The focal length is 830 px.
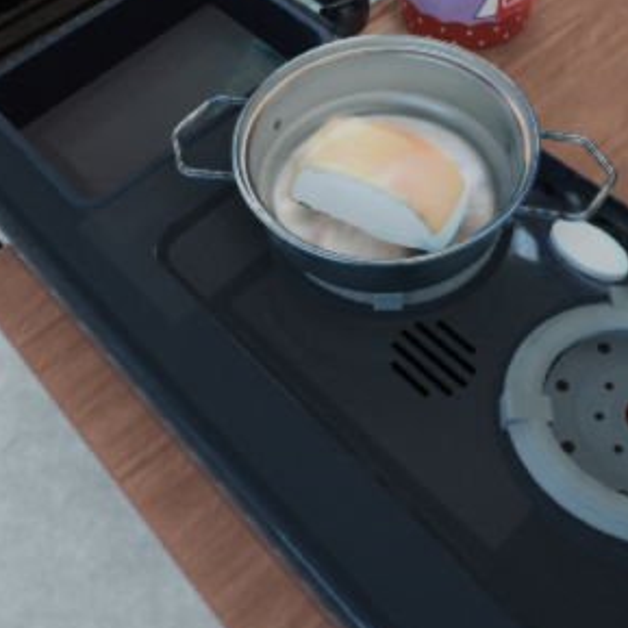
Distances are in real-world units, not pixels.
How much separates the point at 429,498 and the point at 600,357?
2.86 inches

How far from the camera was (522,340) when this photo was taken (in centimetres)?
27.7

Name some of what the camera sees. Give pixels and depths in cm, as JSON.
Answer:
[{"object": "silver pot", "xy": [481, 137], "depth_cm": 30.1}, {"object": "white stove button", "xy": [594, 255], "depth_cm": 28.8}]

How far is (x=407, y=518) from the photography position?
25.0cm

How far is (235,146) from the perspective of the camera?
0.271 meters

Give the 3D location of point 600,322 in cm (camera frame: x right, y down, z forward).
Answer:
(9.1, 0.2, 27.0)

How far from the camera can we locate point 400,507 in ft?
0.825

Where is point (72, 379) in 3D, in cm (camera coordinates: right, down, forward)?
(-9.5, 2.5, 32.5)

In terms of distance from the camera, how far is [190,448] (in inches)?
10.73

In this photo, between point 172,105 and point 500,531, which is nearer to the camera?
point 500,531

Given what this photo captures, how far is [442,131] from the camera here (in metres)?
0.308

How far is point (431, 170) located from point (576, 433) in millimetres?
92

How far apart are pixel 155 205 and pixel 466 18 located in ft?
0.583

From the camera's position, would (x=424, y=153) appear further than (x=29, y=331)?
No

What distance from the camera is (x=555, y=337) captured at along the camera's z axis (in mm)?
268

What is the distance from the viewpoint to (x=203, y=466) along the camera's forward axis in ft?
0.890

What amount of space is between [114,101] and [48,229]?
0.099m
